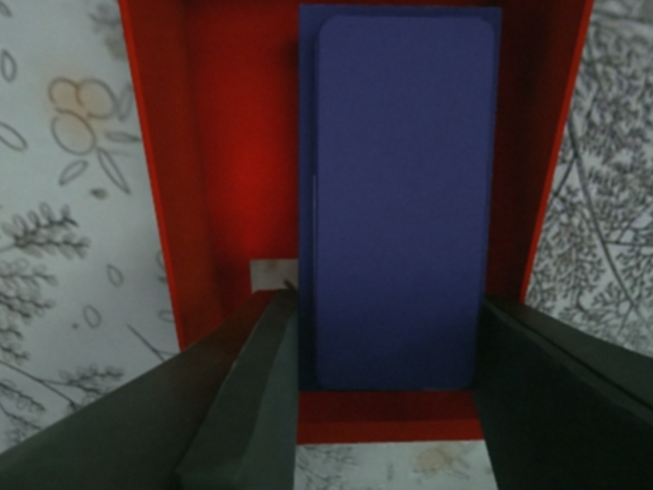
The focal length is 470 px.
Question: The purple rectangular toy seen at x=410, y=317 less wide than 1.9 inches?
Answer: Yes.

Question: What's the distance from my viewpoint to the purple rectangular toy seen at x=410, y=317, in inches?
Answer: 2.9

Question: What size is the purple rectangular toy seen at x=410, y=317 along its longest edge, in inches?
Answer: 2.3

